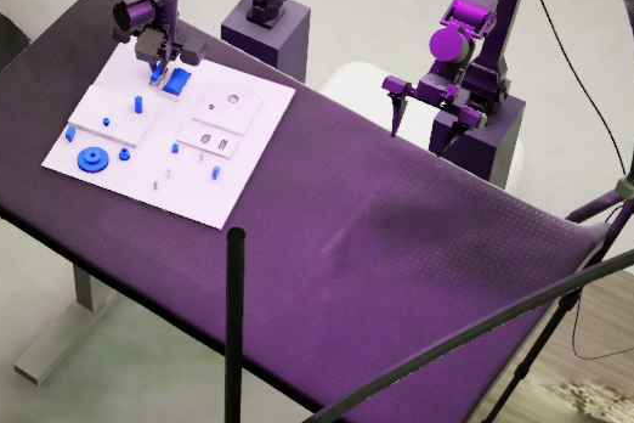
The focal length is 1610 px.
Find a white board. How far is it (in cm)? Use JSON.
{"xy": [239, 117], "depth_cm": 321.3}
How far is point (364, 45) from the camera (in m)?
4.357
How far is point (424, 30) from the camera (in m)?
4.389
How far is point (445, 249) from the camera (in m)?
3.032
